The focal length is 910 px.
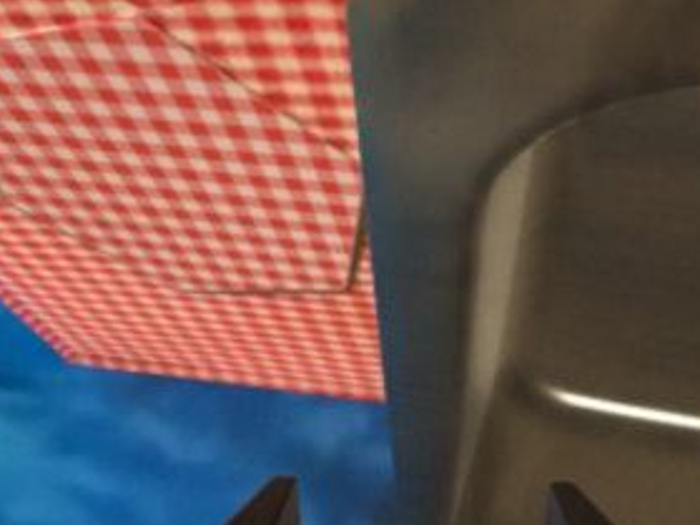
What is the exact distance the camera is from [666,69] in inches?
3.52

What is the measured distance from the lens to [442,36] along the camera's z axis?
0.09 m

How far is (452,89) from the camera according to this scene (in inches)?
3.92

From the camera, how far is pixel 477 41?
0.09 m

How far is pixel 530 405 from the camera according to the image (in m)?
0.30

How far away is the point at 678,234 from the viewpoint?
21.5 cm

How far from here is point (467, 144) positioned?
0.351ft

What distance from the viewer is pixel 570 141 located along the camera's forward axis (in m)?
0.20
